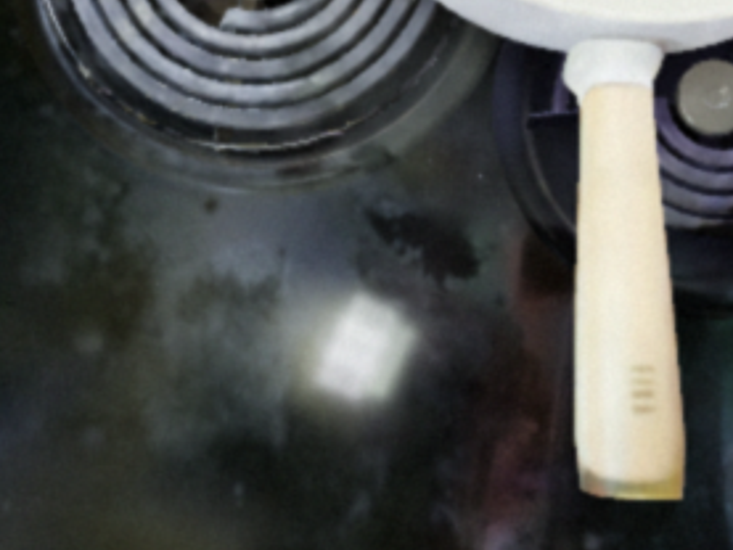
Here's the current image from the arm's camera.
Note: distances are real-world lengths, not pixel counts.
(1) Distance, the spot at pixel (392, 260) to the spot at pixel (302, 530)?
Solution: 130 mm
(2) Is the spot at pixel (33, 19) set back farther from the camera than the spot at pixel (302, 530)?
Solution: Yes
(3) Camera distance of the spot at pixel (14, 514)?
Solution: 249 mm
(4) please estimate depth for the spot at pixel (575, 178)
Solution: 258 mm
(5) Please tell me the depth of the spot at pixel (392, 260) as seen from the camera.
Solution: 243 mm
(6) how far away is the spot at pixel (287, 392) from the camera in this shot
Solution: 238 mm
